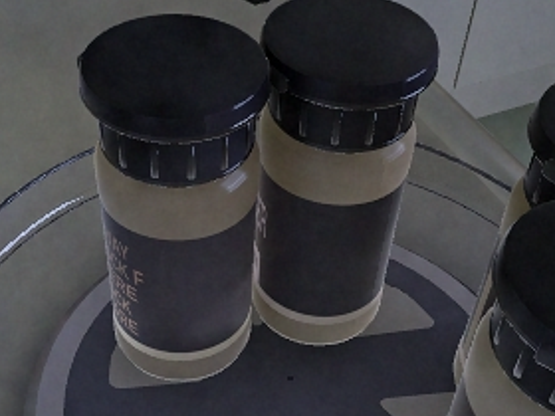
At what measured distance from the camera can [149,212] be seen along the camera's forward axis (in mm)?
200

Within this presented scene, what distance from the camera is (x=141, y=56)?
19.6 cm

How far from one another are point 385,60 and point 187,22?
48 millimetres

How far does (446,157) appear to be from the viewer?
0.997ft

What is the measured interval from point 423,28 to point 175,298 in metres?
0.091

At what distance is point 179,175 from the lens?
0.637ft

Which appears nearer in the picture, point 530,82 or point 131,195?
point 131,195

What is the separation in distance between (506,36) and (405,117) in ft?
4.841

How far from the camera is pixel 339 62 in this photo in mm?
199

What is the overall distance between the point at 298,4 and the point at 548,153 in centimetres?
7.3

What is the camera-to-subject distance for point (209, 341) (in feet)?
0.770

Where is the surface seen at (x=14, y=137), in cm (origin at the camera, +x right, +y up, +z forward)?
(-10.7, 2.9, 35.1)

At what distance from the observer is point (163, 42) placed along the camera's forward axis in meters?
0.200

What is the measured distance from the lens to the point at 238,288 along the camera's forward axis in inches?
9.03

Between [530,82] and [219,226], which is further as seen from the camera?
[530,82]

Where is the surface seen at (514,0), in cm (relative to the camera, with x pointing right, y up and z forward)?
(41.9, 36.6, 155.3)

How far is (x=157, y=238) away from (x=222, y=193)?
0.065 ft

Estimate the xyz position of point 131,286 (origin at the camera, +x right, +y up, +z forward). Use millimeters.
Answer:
(-38, -20, 222)

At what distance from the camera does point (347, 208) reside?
0.219 meters

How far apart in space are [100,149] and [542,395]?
0.379 feet
